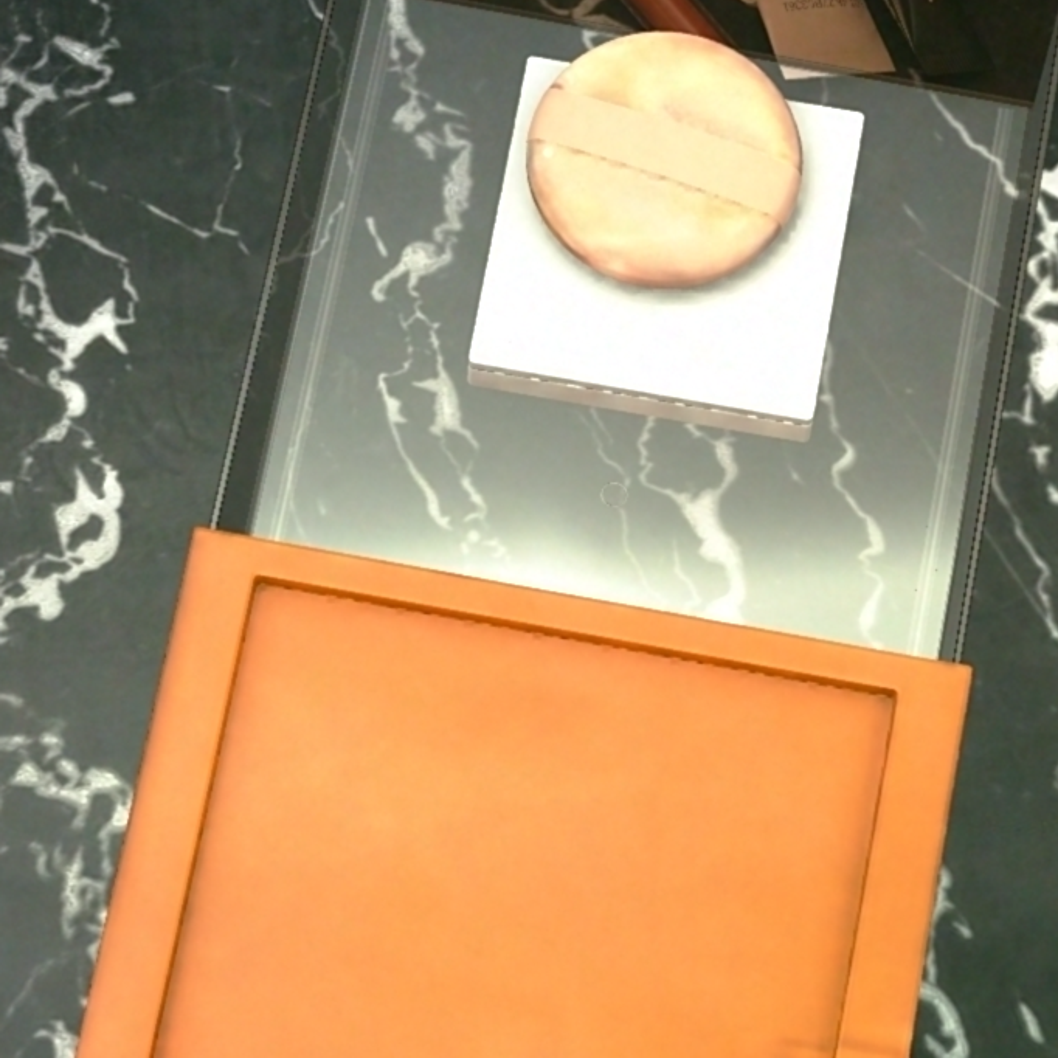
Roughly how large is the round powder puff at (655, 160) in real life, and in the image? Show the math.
Actual size ~ 6.0 cm
Edge pixels: (526, 160), (802, 160)
Size in the image = 802 - 526 = 276 px
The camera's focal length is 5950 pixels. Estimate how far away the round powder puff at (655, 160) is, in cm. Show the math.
Distance from the camera = focal length * actual size / size in the image = 5950 * 6.0 / 276 = 129.3 cm
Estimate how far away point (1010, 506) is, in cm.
147.0
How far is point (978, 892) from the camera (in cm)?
143.0
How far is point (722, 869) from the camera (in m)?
1.196
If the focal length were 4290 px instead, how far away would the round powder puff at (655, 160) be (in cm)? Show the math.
Distance from the camera = focal length * actual size / size in the image = 4290 * 6.0 / 276 = 93.3 cm
